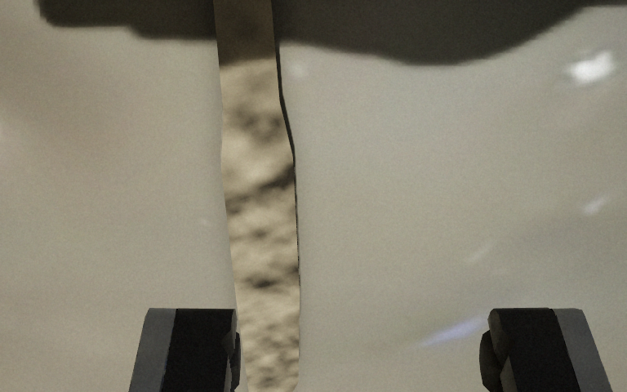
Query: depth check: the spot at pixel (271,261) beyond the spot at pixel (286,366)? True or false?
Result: False.
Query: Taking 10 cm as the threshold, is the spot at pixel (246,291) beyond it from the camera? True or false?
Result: True.
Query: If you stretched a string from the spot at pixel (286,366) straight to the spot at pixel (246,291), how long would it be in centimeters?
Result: 7.5
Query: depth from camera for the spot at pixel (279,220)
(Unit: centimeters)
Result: 25.0
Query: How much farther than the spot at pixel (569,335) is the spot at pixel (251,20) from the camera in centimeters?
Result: 7.8
